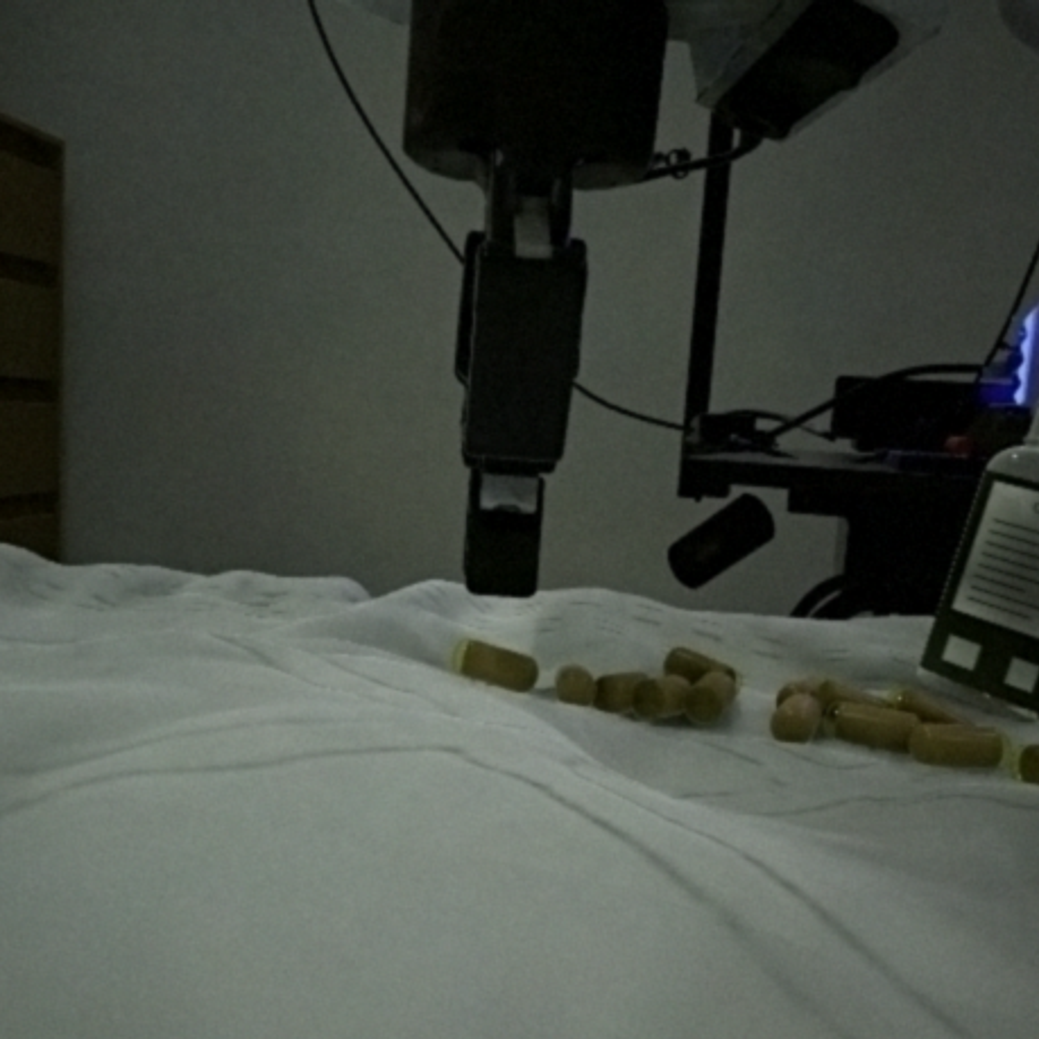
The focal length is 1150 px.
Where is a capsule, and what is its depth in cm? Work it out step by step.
Position in the image: (471, 653)
Opposite edges: (452, 652), (537, 679)
Size in the image = sqrt((537 - 452)^2 + (679 - 652)^2) = 89 px
Actual size ≈ 2.8 cm
Distance = focal length * actual size / size in the image = 1150 * 2.8 / 89 = 36.2 cm
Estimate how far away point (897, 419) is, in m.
1.180
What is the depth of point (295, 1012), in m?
0.119
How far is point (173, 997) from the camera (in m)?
0.119
